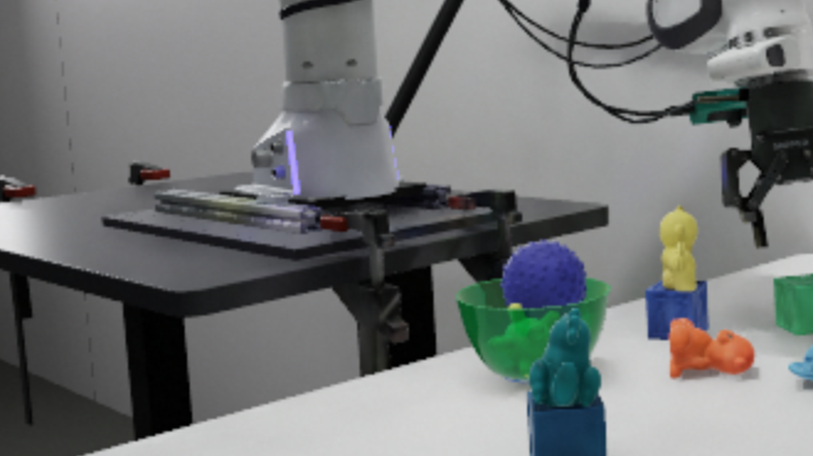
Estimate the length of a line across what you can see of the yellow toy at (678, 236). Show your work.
Real size: about 9.3 cm
Opposite edges: (678, 207), (678, 290)
Size in the image = 290 - 207 = 83 px
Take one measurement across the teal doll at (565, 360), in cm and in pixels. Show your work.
Real size: about 6.8 cm
Opposite edges: (565, 315), (565, 406)
Size in the image = 406 - 315 = 91 px
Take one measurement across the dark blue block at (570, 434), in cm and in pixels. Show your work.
Real size: about 5.6 cm
Opposite edges: (529, 436), (605, 433)
Size in the image = sqrt((605 - 529)^2 + (436 - 433)^2) = 76 px
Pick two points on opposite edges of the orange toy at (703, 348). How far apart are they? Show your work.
Real size: about 7.9 cm
Opposite edges: (670, 348), (753, 348)
Size in the image = 753 - 670 = 83 px
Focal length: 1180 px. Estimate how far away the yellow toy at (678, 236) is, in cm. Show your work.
Distance = focal length * real size / size in the image = 1180 * 9.3 / 83 = 132.2 cm
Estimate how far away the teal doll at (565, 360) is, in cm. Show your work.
Distance = focal length * real size / size in the image = 1180 * 6.8 / 91 = 88.2 cm
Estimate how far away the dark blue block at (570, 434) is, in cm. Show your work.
Distance = focal length * real size / size in the image = 1180 * 5.6 / 76 = 86.9 cm
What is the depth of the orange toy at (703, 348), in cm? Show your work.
Distance = focal length * real size / size in the image = 1180 * 7.9 / 83 = 112.3 cm
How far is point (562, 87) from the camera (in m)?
2.067
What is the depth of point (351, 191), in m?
1.392
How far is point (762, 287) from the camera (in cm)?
151.0
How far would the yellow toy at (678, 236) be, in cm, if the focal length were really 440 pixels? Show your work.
Distance = focal length * real size / size in the image = 440 * 9.3 / 83 = 49.3 cm
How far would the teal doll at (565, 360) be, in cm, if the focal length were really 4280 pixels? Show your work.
Distance = focal length * real size / size in the image = 4280 * 6.8 / 91 = 319.8 cm
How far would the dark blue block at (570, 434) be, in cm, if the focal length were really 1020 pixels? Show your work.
Distance = focal length * real size / size in the image = 1020 * 5.6 / 76 = 75.2 cm
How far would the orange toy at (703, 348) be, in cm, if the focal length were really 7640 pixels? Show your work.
Distance = focal length * real size / size in the image = 7640 * 7.9 / 83 = 727.2 cm
